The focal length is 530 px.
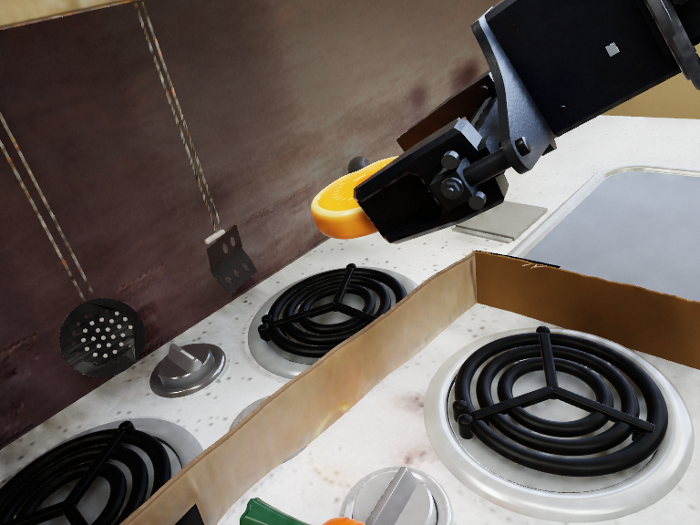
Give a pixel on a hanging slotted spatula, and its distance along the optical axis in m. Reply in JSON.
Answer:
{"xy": [221, 264], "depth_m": 0.383}

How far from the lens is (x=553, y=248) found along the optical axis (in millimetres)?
427

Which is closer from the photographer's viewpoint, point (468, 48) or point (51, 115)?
point (51, 115)

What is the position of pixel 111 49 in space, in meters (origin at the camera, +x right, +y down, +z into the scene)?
(-0.153, -0.137, 0.340)

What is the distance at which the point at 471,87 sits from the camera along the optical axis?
0.22m

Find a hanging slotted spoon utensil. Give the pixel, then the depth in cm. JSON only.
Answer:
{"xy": [114, 332], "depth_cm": 33.2}

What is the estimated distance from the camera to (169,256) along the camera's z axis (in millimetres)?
402

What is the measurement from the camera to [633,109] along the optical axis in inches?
25.54

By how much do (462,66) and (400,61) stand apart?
0.370 feet

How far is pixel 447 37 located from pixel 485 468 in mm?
473

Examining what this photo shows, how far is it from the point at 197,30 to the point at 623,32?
12.18 inches

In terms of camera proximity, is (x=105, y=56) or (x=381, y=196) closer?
(x=381, y=196)

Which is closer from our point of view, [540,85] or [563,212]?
[540,85]

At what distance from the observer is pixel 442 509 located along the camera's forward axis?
0.25m

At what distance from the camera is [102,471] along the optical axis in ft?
0.98

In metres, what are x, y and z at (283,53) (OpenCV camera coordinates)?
(-0.054, -0.172, 0.434)

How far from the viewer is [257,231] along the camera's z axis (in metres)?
0.46

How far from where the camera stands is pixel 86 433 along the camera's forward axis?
0.34 metres

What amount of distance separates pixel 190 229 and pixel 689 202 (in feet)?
1.36
